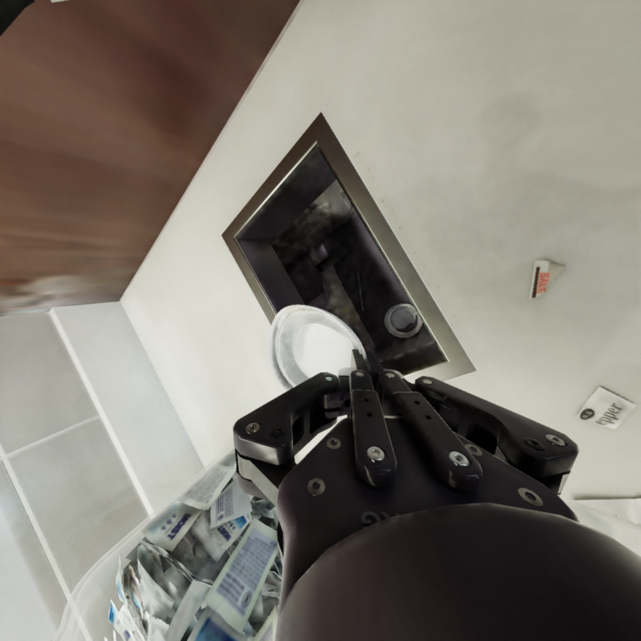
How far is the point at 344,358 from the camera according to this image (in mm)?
176

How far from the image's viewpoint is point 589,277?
0.153 metres

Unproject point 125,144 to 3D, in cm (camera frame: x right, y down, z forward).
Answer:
(-20.8, -18.8, 23.0)

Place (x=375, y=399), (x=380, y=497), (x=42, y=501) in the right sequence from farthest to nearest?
1. (x=42, y=501)
2. (x=375, y=399)
3. (x=380, y=497)

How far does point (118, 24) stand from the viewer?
0.531 ft

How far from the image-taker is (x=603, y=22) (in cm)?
13.0

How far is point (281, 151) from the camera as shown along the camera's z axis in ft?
0.780

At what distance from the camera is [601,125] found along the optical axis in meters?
0.138

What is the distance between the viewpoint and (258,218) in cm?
27.9

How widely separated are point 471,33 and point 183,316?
0.464m

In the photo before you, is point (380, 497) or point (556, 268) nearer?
point (380, 497)

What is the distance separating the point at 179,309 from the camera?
1.262 feet

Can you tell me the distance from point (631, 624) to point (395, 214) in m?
0.223

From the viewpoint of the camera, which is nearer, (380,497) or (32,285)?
(380,497)

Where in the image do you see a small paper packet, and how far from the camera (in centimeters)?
(612, 416), 16.0 centimeters

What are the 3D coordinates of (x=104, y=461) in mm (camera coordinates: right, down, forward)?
(-371, 241, 370)

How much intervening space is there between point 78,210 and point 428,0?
1.333 ft

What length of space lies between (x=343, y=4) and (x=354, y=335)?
284mm
